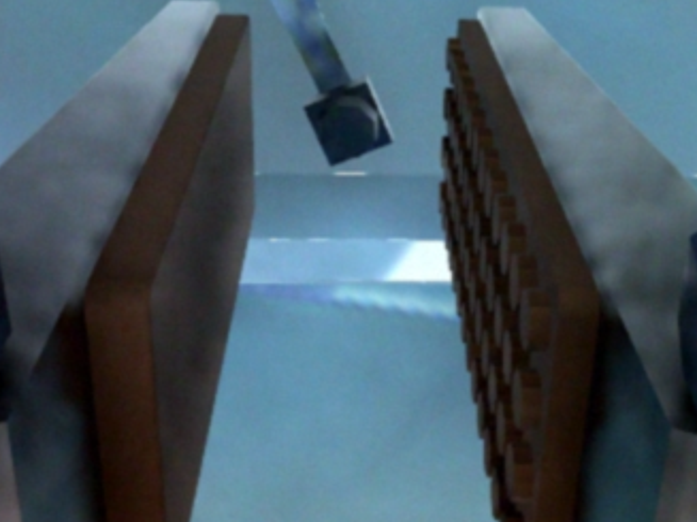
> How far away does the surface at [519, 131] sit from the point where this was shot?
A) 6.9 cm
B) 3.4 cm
A
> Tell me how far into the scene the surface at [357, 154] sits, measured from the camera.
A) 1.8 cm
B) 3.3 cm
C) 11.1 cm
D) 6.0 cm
C
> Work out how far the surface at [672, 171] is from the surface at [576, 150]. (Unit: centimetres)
0.6 cm
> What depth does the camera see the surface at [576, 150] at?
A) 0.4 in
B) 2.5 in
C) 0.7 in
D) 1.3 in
B
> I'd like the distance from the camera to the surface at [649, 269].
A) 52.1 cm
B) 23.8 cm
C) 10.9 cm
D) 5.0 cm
D
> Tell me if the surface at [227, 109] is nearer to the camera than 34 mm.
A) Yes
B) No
B
